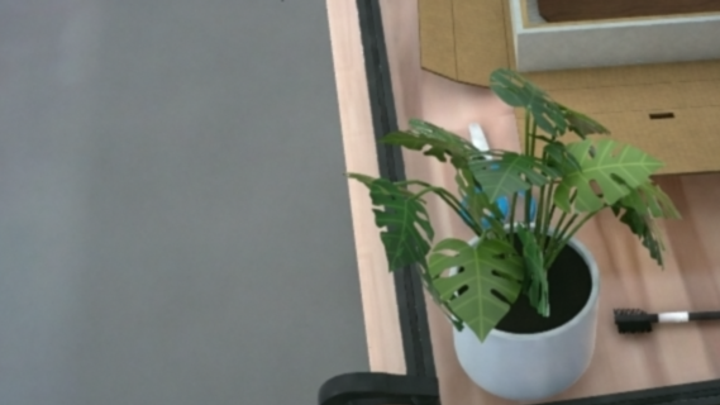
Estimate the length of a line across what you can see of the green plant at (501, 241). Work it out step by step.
Actual size ≈ 14.3 cm
Opposite edges: (430, 296), (627, 144)
Size in the image = sqrt((627 - 430)^2 + (296 - 144)^2) = 249 px
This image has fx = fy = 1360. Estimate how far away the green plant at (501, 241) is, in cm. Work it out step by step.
Depth = focal length * actual size / size in the image = 1360 * 14.3 / 249 = 78.1 cm
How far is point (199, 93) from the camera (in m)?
2.359
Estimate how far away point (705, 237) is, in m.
0.991
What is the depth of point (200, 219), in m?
2.165
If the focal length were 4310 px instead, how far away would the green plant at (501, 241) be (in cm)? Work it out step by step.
Depth = focal length * actual size / size in the image = 4310 * 14.3 / 249 = 247.5 cm
